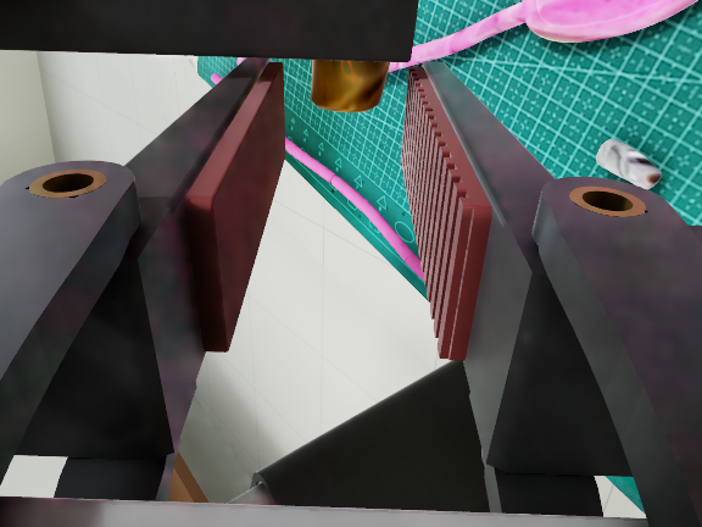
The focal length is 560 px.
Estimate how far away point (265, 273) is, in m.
2.08
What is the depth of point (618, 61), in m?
0.20
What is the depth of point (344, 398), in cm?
188.2
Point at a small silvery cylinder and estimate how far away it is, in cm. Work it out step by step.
Position in the image: (647, 177)
Opposite edges: (599, 148), (659, 179)
Apparent span = sqrt((659 - 599)^2 + (179 - 148)^2) = 68 px
Real span: about 2.2 cm
Distance = focal length * real span / apparent span = 560 * 2.2 / 68 = 18.1 cm
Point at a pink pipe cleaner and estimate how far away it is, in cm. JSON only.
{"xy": [379, 218], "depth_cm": 31.3}
